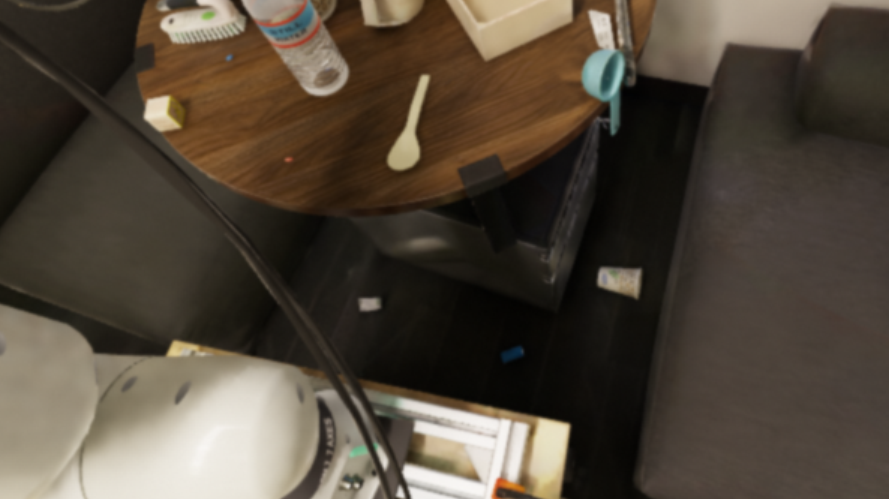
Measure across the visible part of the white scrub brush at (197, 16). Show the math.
Actual span ~ 10.8 cm
Opposite edges: (162, 21), (238, 11)
Span in the image = sqrt((238 - 162)**2 + (21 - 11)**2) = 77 px
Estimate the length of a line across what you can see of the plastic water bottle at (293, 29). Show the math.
Actual span ~ 6.3 cm
Opposite edges: (271, 44), (317, 14)
Span in the image = sqrt((317 - 271)**2 + (44 - 14)**2) = 55 px
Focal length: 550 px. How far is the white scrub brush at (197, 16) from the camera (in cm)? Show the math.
Distance from the camera = focal length * actual span / span in the image = 550 * 10.8 / 77 = 77.1 cm
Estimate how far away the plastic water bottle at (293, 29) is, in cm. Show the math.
Distance from the camera = focal length * actual span / span in the image = 550 * 6.3 / 55 = 63.0 cm
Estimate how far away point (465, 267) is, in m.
1.433
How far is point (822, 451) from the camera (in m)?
1.030
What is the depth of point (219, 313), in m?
1.404
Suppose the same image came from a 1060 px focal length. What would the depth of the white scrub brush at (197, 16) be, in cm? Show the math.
Distance from the camera = focal length * actual span / span in the image = 1060 * 10.8 / 77 = 148.7 cm
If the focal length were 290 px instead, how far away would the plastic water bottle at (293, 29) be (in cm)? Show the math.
Distance from the camera = focal length * actual span / span in the image = 290 * 6.3 / 55 = 33.2 cm
